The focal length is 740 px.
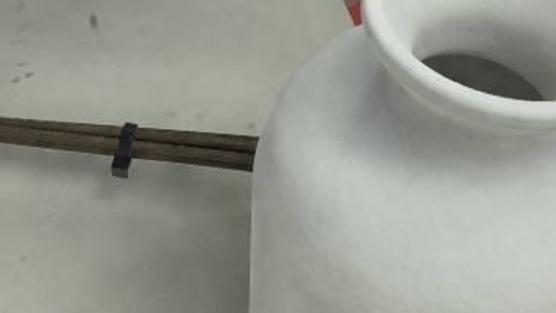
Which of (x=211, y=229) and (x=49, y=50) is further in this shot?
(x=49, y=50)

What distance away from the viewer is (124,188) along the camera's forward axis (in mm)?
258

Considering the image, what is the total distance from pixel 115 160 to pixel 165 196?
0.03 metres

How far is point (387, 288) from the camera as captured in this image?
0.12m

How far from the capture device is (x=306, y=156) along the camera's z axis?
0.12 meters

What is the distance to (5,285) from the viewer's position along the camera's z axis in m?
0.23

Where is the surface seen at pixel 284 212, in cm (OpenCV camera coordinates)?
(0.1, 0.9, 12.6)

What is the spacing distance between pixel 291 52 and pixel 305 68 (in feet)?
0.56

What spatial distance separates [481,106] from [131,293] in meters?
0.16

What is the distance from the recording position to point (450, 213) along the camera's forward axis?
0.373ft

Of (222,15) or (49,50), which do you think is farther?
(222,15)

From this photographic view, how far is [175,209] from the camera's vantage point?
0.832 feet

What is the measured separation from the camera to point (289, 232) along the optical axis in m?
0.13

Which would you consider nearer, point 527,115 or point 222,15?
point 527,115

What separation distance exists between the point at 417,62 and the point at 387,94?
0.80 inches

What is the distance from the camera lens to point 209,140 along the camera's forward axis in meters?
0.23

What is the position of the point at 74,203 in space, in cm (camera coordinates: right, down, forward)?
(-6.8, 1.6, 25.3)

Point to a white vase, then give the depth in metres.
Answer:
(421,200), 0.115 metres
